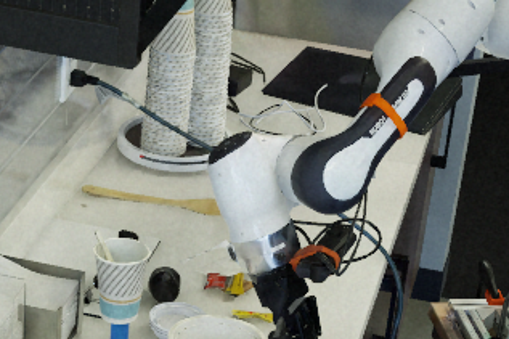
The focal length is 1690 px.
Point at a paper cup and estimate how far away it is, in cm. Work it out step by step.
Position in the image: (126, 269)
Edge pixels: (122, 237), (122, 324)
Size in pixels = 324 − 237 = 87 px
True size ≈ 13.5 cm
Depth = focal length × true size ÷ size in pixels = 1690 × 13.5 ÷ 87 = 262.2 cm
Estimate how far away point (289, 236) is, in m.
2.28
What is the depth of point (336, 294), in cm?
287.3
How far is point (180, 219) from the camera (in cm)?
307.0
